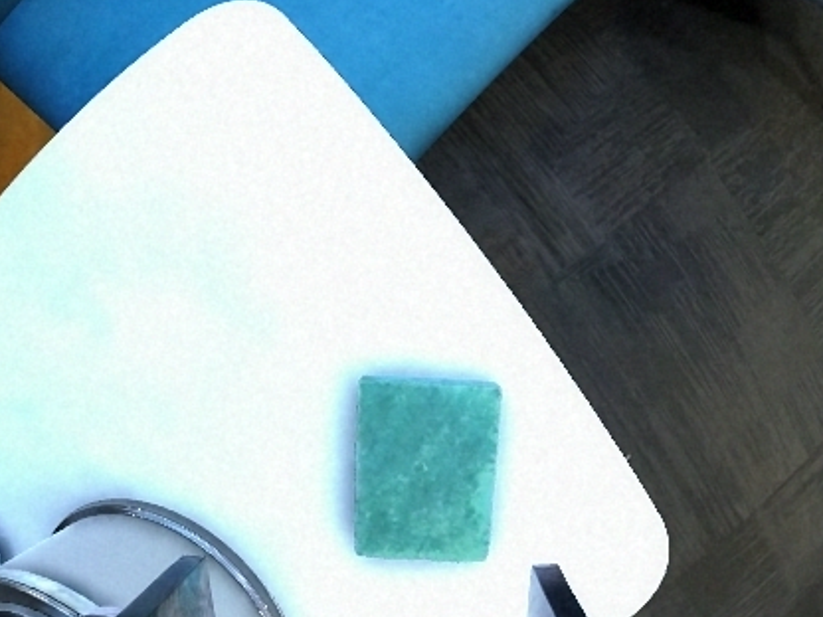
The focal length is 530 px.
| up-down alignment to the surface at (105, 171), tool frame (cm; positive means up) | 15.4 |
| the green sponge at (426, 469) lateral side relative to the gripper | right |
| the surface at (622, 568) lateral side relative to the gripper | right |
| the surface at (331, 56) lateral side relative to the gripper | left |
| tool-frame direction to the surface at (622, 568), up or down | down |
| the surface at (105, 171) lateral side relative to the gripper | left |
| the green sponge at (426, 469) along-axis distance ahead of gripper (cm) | 9.2 |
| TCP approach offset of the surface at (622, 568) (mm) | 109 |
